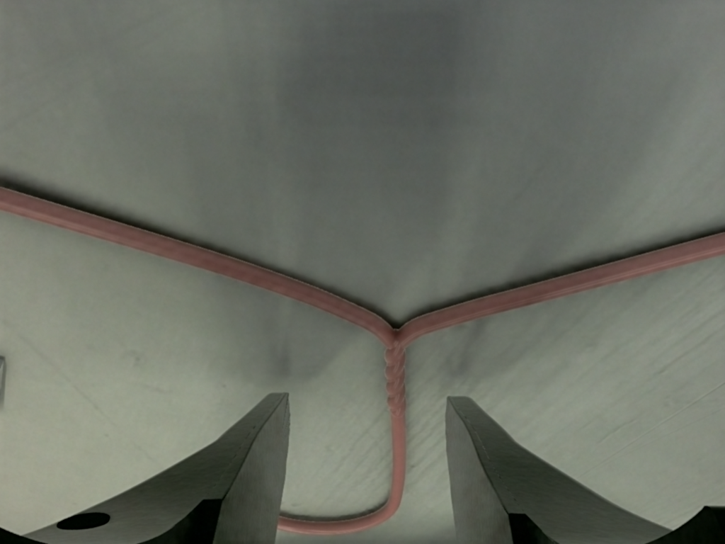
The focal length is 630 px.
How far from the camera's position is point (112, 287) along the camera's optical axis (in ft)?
0.442

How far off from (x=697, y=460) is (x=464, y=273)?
0.355 feet

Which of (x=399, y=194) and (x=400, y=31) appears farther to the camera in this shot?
(x=399, y=194)

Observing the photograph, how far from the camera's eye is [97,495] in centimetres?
20.6

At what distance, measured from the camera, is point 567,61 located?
0.097 m

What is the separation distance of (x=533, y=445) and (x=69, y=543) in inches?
5.52

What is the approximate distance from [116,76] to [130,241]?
3.2 cm

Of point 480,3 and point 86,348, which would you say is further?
point 86,348

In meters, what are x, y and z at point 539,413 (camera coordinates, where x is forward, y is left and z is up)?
(0.167, -0.047, -0.038)

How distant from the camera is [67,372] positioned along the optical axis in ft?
0.516

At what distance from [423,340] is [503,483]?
0.056m

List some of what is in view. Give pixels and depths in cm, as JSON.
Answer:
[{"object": "pink hanger", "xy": [15, 198], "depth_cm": 11.3}]

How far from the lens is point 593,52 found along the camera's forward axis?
0.315 feet

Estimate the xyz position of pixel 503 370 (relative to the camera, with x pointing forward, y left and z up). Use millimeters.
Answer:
(154, -34, -24)

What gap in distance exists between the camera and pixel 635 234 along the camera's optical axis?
4.80 inches

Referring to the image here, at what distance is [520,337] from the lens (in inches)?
5.70

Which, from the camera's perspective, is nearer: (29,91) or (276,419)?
(29,91)

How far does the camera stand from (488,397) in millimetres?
162
